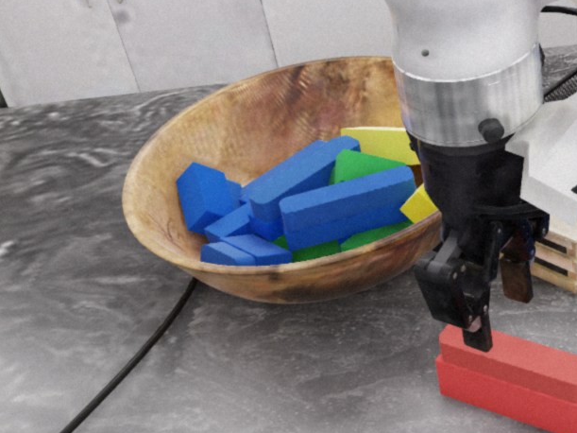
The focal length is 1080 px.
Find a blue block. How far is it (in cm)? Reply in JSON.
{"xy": [308, 221], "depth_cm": 96.6}
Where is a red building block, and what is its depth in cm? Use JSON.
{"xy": [520, 390], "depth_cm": 80.3}
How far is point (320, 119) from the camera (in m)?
1.134
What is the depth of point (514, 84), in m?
0.622
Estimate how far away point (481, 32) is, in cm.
59.7
